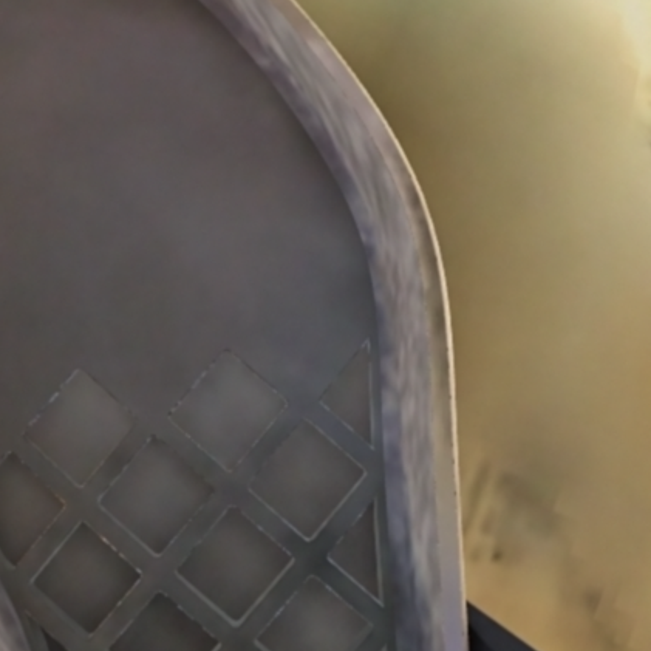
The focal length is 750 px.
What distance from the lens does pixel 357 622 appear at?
101 mm

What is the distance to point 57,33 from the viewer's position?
0.378 feet

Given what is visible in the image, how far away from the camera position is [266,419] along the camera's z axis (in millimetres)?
104

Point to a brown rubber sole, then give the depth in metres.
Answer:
(200, 300), 0.106 metres

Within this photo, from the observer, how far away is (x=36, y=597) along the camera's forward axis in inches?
3.69

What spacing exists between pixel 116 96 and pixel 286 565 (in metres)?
0.076

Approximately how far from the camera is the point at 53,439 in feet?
0.330

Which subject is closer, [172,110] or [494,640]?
[494,640]

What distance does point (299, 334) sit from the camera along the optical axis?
10.6 centimetres

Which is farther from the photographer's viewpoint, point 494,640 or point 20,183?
point 20,183

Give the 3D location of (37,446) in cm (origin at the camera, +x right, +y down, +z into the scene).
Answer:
(-4.1, 1.7, 10.0)

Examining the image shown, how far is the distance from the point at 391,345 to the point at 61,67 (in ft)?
0.228

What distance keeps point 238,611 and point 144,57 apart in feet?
0.286

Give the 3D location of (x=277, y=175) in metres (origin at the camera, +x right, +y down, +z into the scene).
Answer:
(-0.007, -0.023, 0.111)

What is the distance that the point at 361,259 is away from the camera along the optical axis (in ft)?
0.358

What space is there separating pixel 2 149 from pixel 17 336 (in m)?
0.032

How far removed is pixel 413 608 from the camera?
0.312 ft
